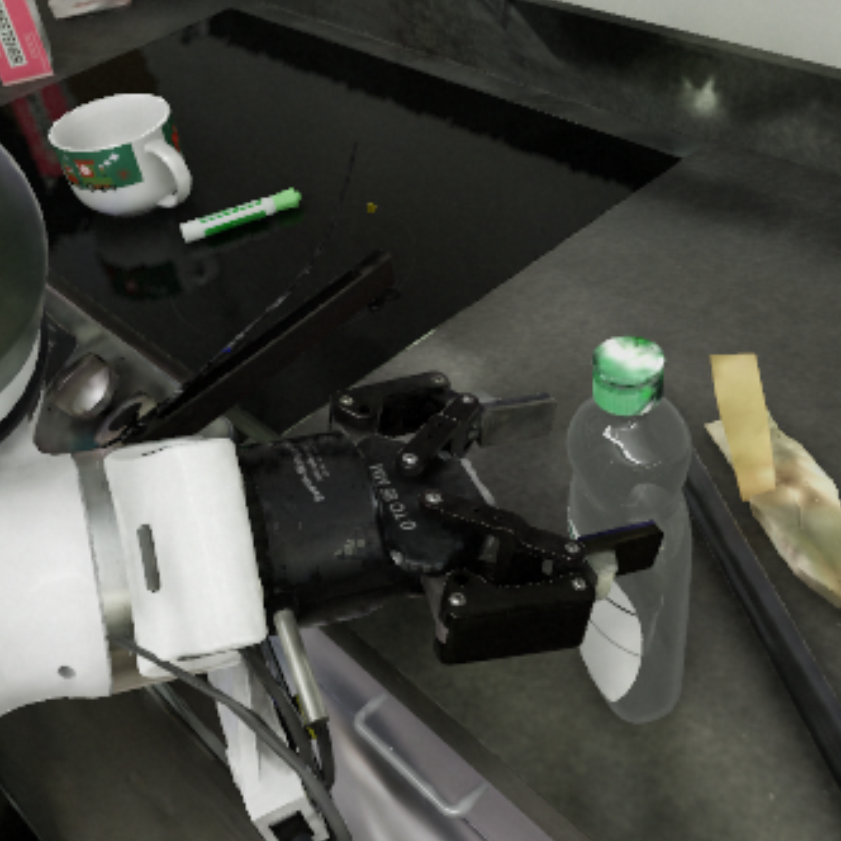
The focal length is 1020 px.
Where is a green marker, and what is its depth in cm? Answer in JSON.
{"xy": [249, 216], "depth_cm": 100.6}
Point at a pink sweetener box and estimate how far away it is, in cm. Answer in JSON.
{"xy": [6, 8], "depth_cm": 130.8}
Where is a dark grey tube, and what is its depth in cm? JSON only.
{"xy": [829, 723], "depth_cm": 52.7}
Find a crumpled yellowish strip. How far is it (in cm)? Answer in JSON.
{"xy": [801, 505], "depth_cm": 65.0}
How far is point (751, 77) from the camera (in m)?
0.964
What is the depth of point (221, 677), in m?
0.411
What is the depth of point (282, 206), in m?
1.016
